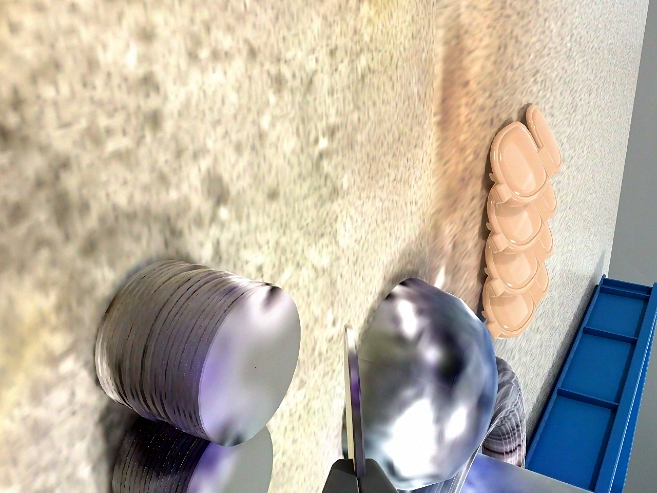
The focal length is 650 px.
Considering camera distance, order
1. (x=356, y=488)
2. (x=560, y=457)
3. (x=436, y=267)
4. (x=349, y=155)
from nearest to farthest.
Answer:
1. (x=356, y=488)
2. (x=349, y=155)
3. (x=436, y=267)
4. (x=560, y=457)

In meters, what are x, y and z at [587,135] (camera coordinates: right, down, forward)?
(0.274, -0.118, 0.688)

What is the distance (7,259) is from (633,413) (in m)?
1.12

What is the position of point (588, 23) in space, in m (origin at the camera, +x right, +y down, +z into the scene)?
(0.235, -0.201, 0.586)

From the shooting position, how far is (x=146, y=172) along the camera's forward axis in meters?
0.16

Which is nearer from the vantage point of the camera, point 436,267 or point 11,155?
point 11,155

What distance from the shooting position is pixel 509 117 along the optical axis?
421 mm

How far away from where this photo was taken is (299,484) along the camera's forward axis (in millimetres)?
258

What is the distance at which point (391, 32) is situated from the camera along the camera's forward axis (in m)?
0.26

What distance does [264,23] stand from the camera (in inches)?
7.30

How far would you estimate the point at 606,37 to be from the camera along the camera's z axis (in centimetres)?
68.1

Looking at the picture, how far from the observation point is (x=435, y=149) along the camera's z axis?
1.041ft

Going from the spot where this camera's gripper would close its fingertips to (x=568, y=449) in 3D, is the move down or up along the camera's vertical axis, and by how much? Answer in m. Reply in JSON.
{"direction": "down", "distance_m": 0.176}

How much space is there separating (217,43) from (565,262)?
0.62 metres

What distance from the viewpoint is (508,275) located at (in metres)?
0.43

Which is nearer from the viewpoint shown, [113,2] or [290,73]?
[113,2]

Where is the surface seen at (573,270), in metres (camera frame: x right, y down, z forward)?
(0.292, 0.028, 0.776)

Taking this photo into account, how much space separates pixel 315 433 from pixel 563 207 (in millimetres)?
467

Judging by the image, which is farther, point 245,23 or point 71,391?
point 245,23

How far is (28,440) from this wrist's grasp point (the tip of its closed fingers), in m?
0.08

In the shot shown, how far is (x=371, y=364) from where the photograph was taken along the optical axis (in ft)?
0.92

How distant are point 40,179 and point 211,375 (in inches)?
2.12

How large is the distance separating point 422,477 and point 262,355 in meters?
0.17

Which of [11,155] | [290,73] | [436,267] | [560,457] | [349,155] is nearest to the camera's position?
[11,155]

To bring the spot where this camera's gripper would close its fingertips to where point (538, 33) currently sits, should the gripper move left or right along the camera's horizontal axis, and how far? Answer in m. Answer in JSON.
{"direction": "right", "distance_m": 0.138}

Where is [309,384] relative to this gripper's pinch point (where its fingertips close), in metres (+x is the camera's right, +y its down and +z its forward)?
(-0.012, 0.013, 0.143)

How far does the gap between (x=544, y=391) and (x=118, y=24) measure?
2.365ft
